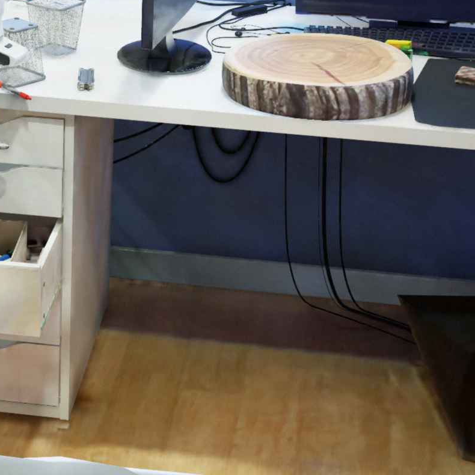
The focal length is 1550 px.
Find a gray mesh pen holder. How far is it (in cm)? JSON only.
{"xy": [59, 49], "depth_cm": 312.2}
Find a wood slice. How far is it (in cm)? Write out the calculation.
Pixel: (343, 64)
Edges: (222, 76), (413, 76)
Span in pixels = 413 - 222 = 191 px
True span ≈ 35.9 cm
Distance = focal length × true span / span in pixels = 1550 × 35.9 / 191 = 291.3 cm
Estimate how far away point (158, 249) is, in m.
3.845
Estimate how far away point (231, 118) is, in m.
2.871
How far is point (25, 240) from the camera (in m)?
3.055
